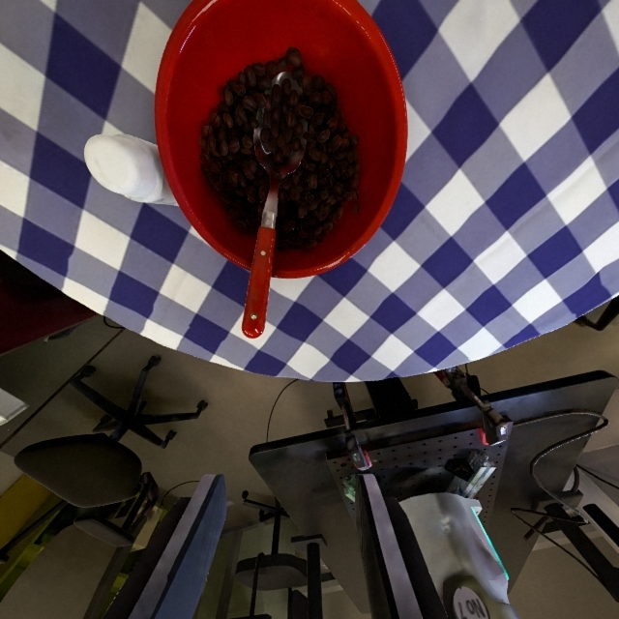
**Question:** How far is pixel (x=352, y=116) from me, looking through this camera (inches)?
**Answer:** Roughly 6.2 in from the viewpoint.

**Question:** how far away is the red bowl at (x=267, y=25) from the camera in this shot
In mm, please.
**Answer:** The camera is 124 mm from the red bowl at (x=267, y=25).

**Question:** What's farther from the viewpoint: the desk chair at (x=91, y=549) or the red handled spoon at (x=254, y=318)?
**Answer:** The desk chair.

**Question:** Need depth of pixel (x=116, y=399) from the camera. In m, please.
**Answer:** Approximately 1.321 m.

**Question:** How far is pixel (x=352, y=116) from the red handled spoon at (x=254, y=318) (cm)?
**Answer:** Just about 17.2 cm.

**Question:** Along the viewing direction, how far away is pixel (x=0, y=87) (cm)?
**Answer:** 15.9 cm from the camera.

